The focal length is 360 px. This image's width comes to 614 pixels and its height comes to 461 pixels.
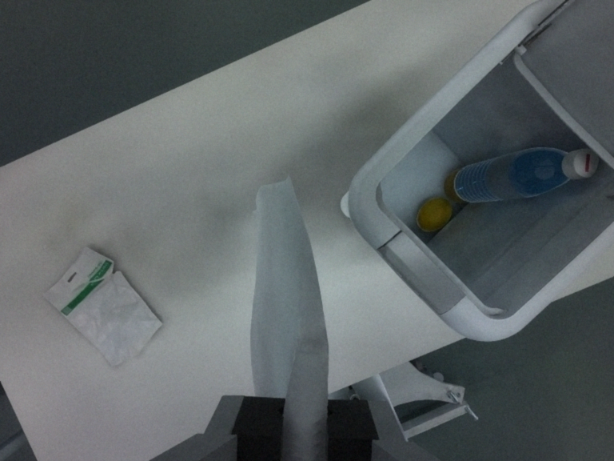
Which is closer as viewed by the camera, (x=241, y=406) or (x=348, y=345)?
(x=241, y=406)

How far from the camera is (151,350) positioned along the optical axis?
25.33 inches

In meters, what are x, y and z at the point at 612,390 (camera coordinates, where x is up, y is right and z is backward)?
(-0.618, 1.183, -1.397)

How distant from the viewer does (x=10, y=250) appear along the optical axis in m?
0.638

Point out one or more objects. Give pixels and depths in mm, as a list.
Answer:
- white plastic bag (286, 291): 106 mm

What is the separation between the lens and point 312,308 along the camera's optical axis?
0.295ft

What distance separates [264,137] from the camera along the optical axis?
62.3 cm

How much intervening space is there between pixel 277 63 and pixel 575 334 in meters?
1.496

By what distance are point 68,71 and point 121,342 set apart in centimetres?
122.3

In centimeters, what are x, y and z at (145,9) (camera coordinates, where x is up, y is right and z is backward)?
(82.7, -60.3, -134.9)

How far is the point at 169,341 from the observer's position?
642 mm

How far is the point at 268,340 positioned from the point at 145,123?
0.611 metres

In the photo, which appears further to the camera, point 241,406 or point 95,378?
point 95,378

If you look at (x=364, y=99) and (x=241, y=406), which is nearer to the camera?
(x=241, y=406)

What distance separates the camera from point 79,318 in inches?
24.96

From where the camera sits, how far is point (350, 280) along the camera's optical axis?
63.4 cm

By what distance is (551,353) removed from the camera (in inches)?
54.85

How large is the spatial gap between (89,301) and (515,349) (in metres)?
1.449
